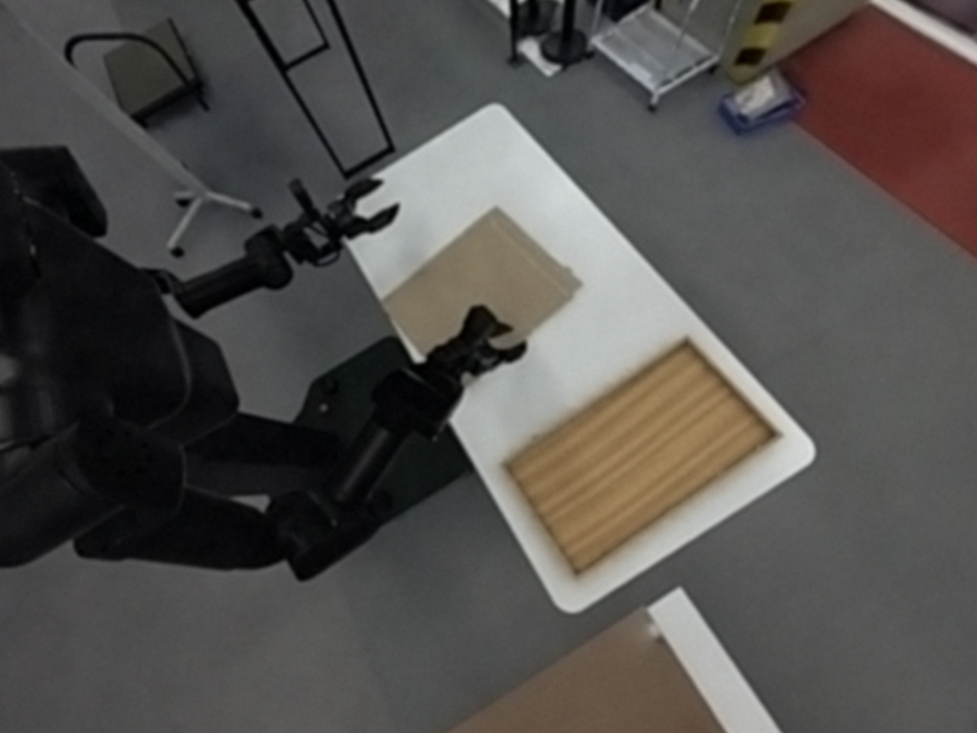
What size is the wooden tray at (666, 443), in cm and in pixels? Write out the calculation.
True span ≈ 47.4 cm
Edges: (539, 520), (728, 389)
Span in the image = sqrt((728 - 539)^2 + (520 - 389)^2) = 230 px
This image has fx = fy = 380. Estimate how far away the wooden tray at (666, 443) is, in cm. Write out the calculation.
Depth = focal length * true span / span in the image = 380 * 47.4 / 230 = 78.3 cm
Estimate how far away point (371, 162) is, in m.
2.17
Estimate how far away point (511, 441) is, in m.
0.84
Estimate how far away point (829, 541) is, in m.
1.34
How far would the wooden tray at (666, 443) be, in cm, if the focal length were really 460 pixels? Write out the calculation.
Depth = focal length * true span / span in the image = 460 * 47.4 / 230 = 94.8 cm
